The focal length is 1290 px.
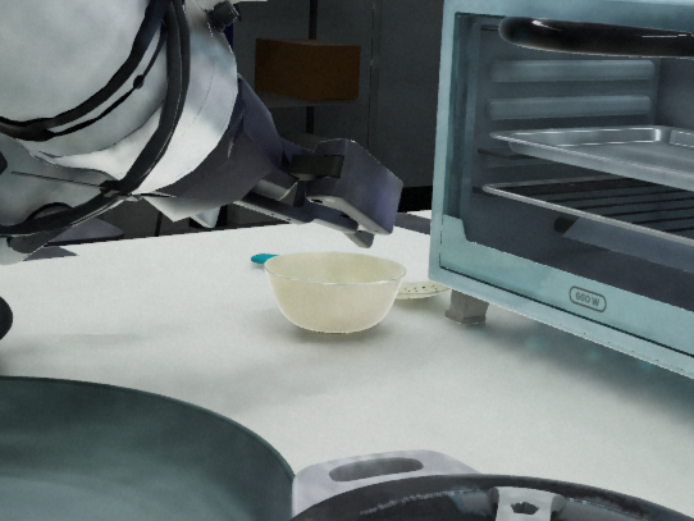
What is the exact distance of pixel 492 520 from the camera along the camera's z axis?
11.12 inches

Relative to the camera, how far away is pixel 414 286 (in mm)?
841

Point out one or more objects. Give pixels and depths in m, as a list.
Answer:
- small cream bowl (355, 287): 0.709 m

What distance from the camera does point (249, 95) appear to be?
55.2cm

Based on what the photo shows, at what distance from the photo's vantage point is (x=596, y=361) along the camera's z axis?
0.715 metres

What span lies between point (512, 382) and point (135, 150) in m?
0.272

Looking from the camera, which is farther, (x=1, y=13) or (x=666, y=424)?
(x=666, y=424)

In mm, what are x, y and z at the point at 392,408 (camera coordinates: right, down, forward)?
(22, 72, 623)

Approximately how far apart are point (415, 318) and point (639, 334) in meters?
0.189

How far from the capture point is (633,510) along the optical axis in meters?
0.309

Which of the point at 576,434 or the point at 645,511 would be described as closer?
the point at 645,511

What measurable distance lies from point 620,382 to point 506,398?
7.3 cm

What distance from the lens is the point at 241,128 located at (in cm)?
54.2

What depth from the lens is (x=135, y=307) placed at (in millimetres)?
781

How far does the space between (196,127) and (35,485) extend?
152 mm

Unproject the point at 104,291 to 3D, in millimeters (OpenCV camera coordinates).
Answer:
(-153, 19, 817)

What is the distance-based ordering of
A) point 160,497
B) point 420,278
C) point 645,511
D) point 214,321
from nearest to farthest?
point 645,511 < point 160,497 < point 214,321 < point 420,278

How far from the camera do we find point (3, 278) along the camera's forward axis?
837 millimetres
